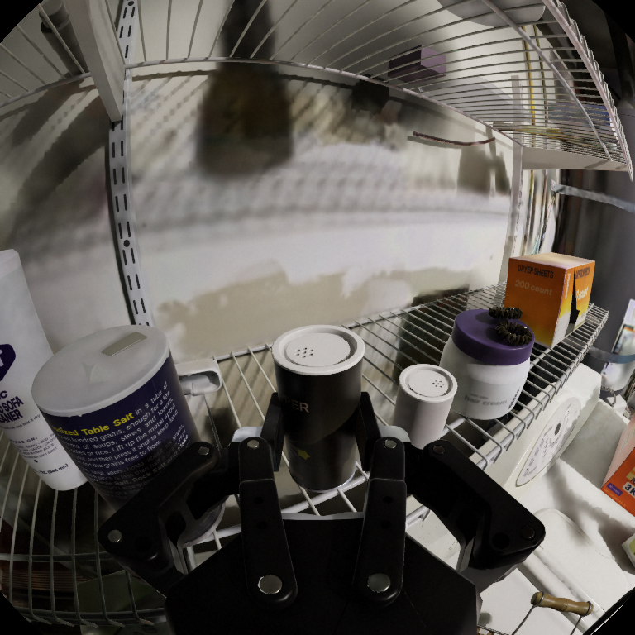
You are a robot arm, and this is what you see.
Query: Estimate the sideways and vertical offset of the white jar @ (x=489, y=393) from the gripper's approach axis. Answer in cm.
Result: Right: 16.2cm, down: 5.1cm
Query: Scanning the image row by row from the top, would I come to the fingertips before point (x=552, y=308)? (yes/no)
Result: No
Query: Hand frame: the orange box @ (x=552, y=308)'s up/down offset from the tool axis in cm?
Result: Up: 0.2cm
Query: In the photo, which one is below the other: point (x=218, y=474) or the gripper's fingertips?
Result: Point (x=218, y=474)
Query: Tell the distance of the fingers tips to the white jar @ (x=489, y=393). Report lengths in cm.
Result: 18.5cm
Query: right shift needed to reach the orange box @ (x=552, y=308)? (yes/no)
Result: Yes
